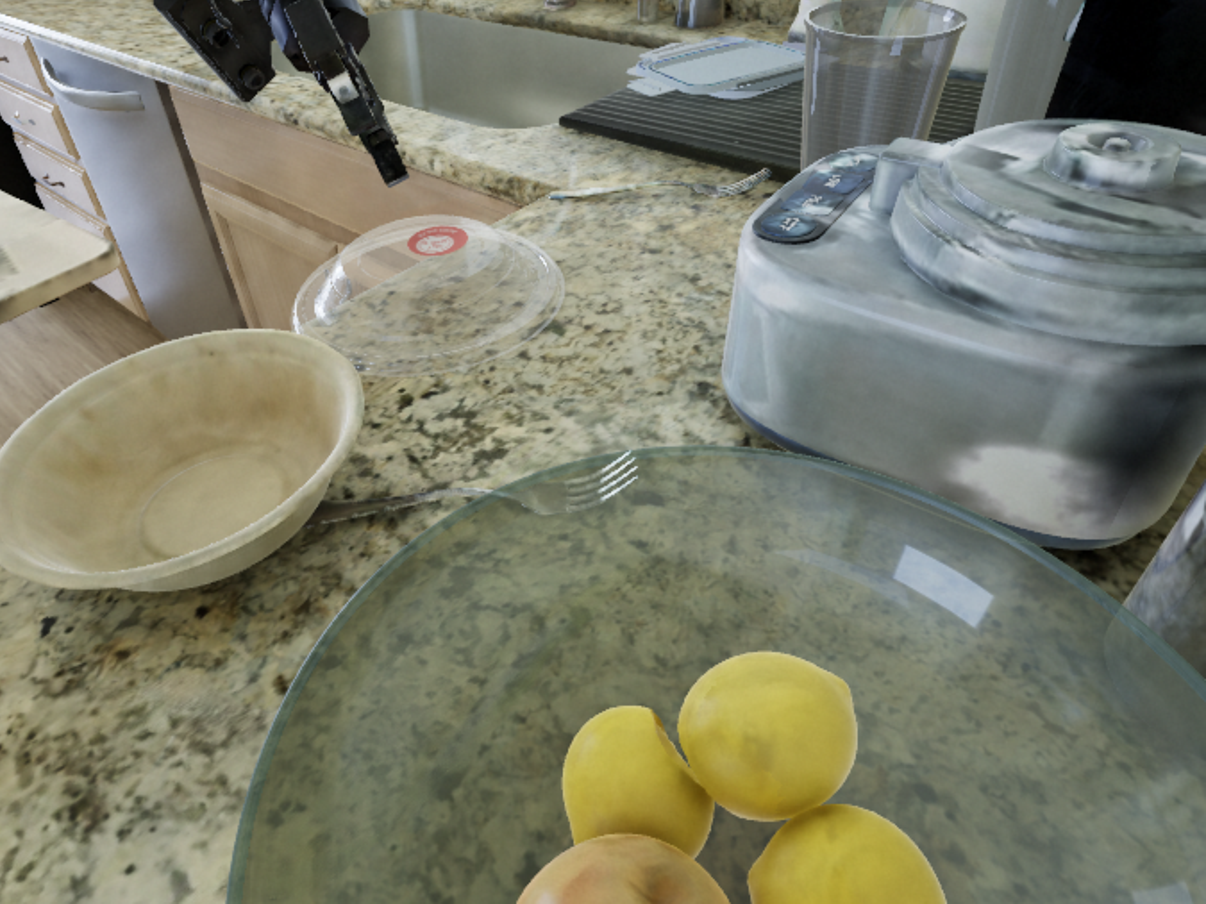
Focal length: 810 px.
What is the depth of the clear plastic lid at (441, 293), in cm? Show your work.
Physical size ~ 21.9 cm
Edge pixels: (291, 310), (564, 280)
Apparent size = sqrt((564 - 291)**2 + (310 - 280)**2) = 275 px
Depth = focal length * physical size / apparent size = 810 * 21.9 / 275 = 64.5 cm
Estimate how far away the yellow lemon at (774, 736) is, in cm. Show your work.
Physical size ~ 6.1 cm
Edge pixels: (679, 736), (857, 736)
Apparent size = 857 - 679 = 178 px
Depth = focal length * physical size / apparent size = 810 * 6.1 / 178 = 27.8 cm
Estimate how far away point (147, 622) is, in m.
0.422
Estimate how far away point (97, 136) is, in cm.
173.5
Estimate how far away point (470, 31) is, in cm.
149.2
